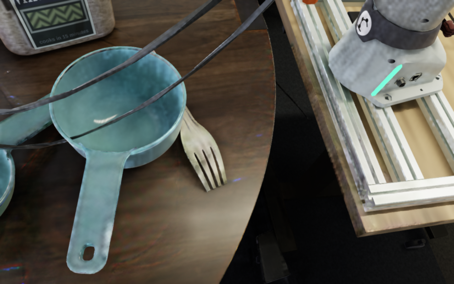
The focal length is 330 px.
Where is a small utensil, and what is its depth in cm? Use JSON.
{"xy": [192, 143], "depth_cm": 26.9}
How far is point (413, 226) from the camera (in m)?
0.548
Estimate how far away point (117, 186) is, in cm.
20.3
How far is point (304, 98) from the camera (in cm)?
170.4
